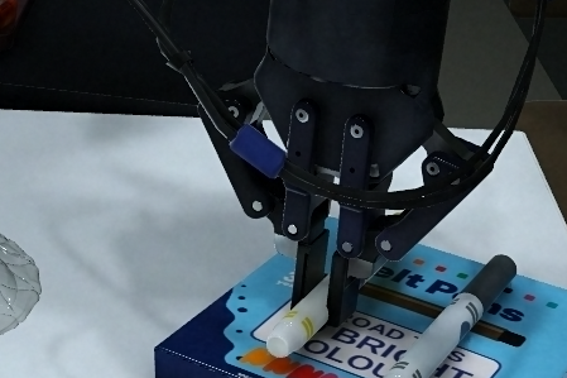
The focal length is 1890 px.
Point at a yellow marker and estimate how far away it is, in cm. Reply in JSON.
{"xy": [292, 328], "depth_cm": 82.1}
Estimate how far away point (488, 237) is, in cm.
99.8
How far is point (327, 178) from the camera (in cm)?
83.6
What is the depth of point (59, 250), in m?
0.946
